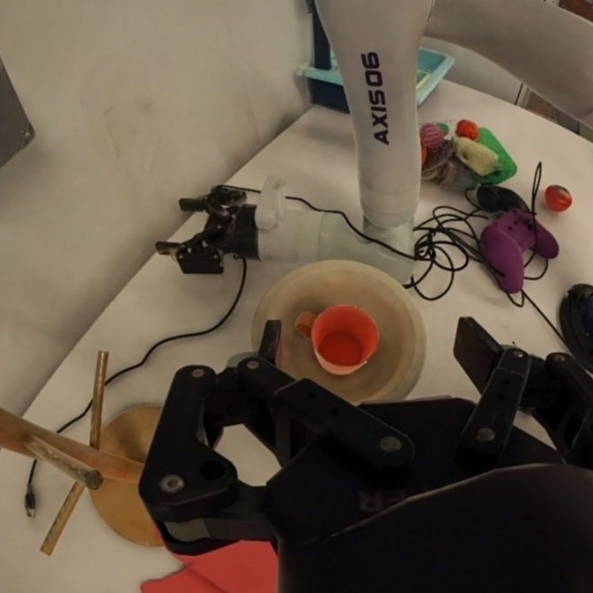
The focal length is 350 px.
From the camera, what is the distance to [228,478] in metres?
0.070

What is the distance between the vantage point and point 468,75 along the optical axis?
0.866m

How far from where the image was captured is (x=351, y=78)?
0.787 feet

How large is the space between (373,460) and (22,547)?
501 millimetres

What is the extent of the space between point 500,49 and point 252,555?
0.519 m

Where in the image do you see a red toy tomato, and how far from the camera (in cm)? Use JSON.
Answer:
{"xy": [559, 196], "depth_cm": 50.7}

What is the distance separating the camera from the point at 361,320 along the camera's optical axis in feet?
1.030

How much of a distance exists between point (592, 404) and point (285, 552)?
0.332 feet

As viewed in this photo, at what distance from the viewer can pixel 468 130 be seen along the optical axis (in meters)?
0.534

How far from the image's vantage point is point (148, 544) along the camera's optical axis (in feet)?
0.919

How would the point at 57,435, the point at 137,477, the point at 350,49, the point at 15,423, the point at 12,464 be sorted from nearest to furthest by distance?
the point at 15,423
the point at 57,435
the point at 350,49
the point at 137,477
the point at 12,464

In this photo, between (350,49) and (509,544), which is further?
(350,49)

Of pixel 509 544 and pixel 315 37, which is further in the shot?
pixel 315 37

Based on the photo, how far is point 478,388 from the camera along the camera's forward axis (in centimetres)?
13.5

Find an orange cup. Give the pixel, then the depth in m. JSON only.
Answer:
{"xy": [335, 326], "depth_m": 0.331}

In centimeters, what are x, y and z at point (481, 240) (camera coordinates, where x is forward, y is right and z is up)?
(46.9, 27.8, 8.3)

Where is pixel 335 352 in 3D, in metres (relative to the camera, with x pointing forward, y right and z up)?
(0.327, 0.037, -0.054)

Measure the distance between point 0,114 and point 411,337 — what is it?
412mm

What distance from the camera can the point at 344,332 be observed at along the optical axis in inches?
13.29

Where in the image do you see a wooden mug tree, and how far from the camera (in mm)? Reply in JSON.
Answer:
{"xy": [119, 496], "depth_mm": 306}
